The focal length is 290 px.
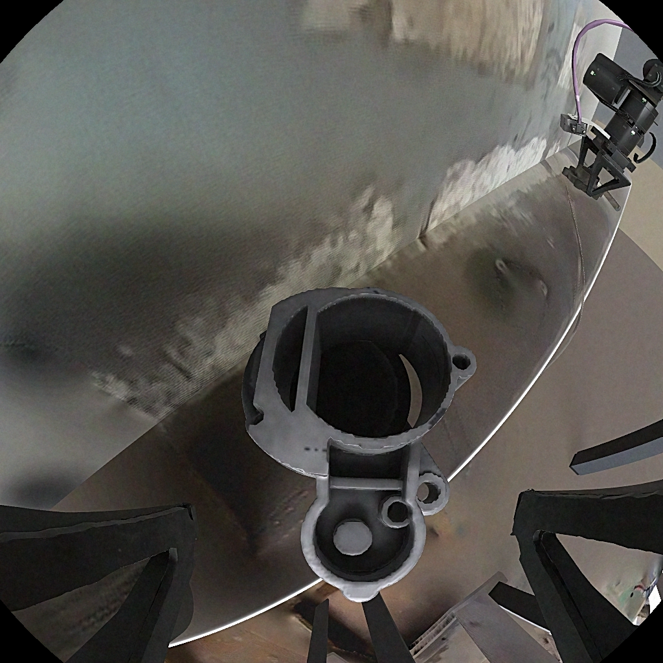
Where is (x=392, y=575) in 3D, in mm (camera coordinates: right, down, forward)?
(23, 94, 84)

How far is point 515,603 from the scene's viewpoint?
14.06 inches

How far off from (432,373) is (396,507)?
0.240 ft

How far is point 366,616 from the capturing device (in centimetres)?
31.1

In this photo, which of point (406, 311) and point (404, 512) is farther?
point (406, 311)

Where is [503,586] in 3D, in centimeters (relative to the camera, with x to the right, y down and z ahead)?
(43.0, 63.8, 44.5)

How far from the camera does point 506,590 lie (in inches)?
16.54

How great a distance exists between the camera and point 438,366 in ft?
0.469

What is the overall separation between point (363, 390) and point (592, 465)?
2.900 ft

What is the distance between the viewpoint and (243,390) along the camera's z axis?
0.138 m

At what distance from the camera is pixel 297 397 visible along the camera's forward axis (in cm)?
12.0

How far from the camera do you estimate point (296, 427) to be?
0.371 ft

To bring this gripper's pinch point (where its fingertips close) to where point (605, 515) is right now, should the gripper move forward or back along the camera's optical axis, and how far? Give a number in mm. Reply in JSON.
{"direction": "back", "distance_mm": 31}

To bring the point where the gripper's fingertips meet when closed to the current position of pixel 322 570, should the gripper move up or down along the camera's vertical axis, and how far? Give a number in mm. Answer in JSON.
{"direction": "down", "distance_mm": 40}

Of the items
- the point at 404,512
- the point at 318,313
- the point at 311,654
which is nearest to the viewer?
the point at 404,512

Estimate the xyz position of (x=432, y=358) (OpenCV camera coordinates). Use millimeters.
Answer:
(54, 14, 149)

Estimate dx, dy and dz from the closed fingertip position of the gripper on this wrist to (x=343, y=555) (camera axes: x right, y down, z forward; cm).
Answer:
(-0.3, 4.5, 3.9)

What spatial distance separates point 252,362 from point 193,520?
0.300 ft

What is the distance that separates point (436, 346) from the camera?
0.142 m

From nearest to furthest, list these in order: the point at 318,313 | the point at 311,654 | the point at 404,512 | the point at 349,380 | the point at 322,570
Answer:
the point at 322,570 → the point at 404,512 → the point at 318,313 → the point at 349,380 → the point at 311,654

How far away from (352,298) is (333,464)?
3.19 inches

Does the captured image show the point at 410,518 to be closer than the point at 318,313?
Yes

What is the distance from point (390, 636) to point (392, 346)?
0.380m

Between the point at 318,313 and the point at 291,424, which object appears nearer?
the point at 291,424

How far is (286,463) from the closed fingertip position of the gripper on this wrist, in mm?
51

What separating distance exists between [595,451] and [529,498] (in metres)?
0.905

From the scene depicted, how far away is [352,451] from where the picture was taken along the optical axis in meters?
0.121
